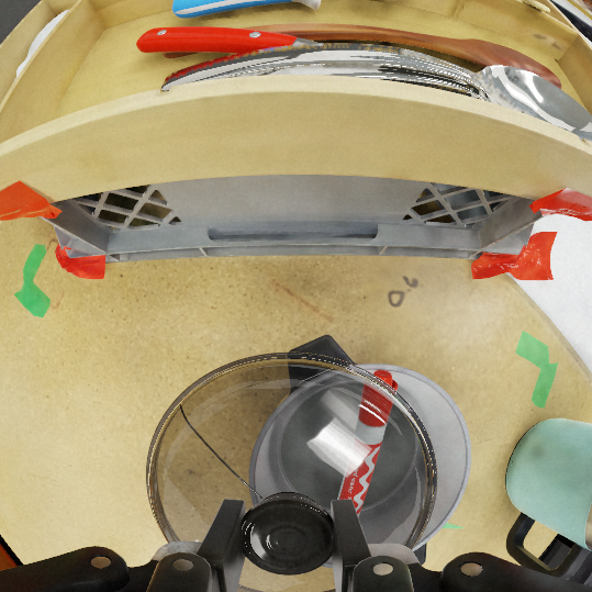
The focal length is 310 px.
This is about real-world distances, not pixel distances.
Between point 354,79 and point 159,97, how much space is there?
5.5 centimetres

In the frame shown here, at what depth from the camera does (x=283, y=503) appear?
0.078m

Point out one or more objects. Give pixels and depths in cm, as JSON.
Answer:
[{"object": "serving spoon", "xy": [553, 110], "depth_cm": 10.2}, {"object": "teal mug", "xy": [578, 489], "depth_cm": 10.8}, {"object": "red handled utensil", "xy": [222, 42], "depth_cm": 10.4}]

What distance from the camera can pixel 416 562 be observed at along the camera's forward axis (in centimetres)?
5.1

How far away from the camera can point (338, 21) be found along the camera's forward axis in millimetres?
127

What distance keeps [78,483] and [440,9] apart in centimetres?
45.9

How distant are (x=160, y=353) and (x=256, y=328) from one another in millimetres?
74

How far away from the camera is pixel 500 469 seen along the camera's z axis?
0.191 metres

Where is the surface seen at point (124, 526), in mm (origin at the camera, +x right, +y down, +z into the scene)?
(-145, 191, 181)

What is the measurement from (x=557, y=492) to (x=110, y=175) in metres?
0.307

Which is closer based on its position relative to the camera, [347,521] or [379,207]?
[347,521]

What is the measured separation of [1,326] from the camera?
0.214m

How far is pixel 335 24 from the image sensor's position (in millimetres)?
114

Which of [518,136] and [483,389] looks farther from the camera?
[483,389]

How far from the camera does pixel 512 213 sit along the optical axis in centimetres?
16.1

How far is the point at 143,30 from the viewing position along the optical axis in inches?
5.10

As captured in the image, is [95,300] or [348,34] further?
[95,300]

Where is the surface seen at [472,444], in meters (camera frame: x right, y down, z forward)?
(0.139, 0.115, 0.197)
